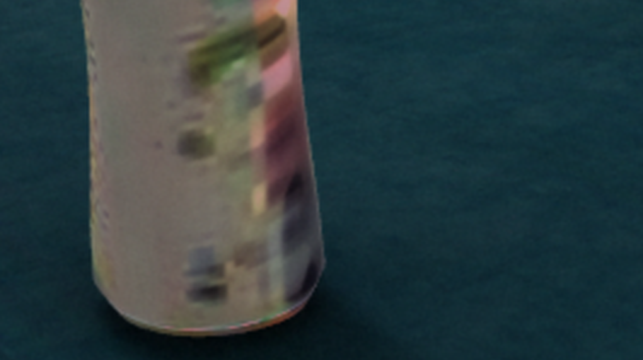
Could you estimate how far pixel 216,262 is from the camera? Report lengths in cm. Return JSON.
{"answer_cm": 39.4}
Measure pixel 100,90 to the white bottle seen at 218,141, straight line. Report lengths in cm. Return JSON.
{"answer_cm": 3.5}
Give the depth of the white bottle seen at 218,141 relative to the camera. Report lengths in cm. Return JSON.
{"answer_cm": 38.4}
